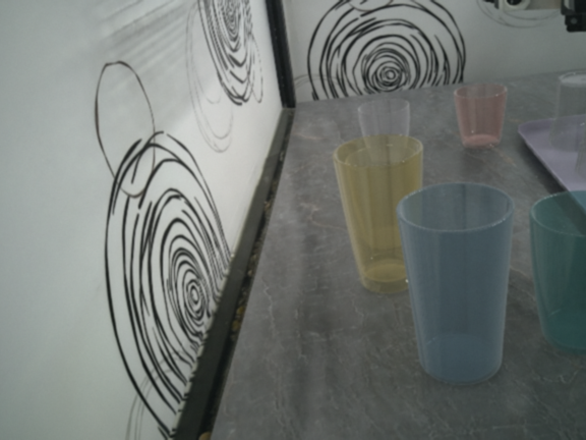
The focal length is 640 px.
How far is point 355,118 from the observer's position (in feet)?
3.75

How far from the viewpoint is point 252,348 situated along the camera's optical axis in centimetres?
58.0

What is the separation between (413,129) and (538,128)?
0.633 ft

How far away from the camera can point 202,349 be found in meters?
0.62

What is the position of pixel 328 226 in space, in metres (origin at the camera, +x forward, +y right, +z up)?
(0.778, 0.043, -0.008)

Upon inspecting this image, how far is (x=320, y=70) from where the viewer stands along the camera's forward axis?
1.33 meters

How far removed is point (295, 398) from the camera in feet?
1.68

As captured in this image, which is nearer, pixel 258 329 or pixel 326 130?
pixel 258 329

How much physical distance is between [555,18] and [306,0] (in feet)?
1.59

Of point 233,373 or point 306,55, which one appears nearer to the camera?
point 233,373

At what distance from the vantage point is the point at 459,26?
1261 millimetres

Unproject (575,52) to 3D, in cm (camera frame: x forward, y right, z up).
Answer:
(126.4, 55.8, 33.1)

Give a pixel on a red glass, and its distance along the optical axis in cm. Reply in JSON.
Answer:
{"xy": [478, 100], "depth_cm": 88.6}

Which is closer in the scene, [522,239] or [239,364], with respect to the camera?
[239,364]

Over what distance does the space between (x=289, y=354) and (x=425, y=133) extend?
22.24 inches

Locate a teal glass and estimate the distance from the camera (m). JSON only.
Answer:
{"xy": [585, 273], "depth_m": 0.465}

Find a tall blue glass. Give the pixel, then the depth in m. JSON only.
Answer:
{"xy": [468, 277], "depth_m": 0.447}

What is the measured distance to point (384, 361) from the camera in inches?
21.22

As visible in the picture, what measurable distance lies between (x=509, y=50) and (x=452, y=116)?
0.996 feet

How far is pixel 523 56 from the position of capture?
1276 mm
